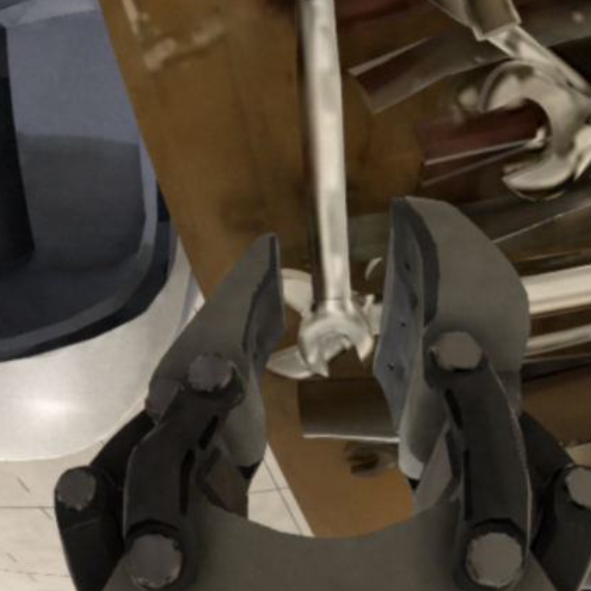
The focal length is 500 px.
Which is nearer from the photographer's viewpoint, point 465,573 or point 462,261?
point 465,573

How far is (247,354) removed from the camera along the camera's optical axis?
0.096 metres

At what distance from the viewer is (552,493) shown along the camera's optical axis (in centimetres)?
7.1

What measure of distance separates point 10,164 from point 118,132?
136 millimetres

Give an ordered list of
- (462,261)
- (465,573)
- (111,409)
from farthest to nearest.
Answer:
(111,409) → (462,261) → (465,573)

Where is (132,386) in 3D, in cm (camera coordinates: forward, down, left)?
(37.9, 7.4, 13.0)

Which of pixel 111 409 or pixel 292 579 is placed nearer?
pixel 292 579

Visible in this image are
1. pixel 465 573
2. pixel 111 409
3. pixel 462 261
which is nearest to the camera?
pixel 465 573

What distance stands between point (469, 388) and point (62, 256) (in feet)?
1.405

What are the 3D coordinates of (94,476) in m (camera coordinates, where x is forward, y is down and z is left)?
(0.079, 0.032, 0.035)

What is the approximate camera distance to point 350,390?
213 mm

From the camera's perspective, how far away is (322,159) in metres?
0.158

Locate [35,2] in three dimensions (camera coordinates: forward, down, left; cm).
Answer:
(31.8, -23.6, 21.8)

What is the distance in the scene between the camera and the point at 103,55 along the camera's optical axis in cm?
34.6

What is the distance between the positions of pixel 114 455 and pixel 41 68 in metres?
0.390

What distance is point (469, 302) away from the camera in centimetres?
7.9

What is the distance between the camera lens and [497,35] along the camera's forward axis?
5.52 inches

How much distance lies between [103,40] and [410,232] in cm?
36.4

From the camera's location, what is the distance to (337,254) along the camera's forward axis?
0.175m

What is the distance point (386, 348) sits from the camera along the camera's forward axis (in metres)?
0.122

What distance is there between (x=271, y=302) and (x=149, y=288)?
0.388 metres

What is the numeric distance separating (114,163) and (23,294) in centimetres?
13.8

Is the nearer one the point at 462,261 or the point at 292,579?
the point at 292,579
